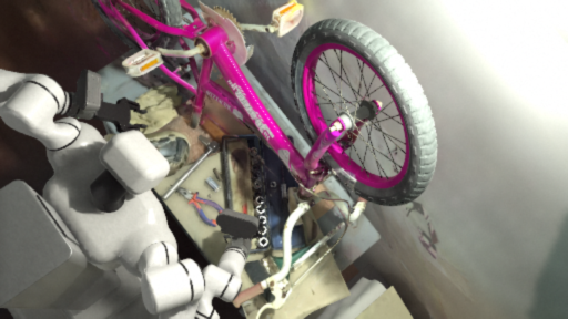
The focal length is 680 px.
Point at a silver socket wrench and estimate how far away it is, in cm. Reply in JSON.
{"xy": [211, 147], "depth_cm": 192.1}
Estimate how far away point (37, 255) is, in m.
1.15
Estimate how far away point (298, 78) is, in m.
1.50
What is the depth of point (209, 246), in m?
1.89
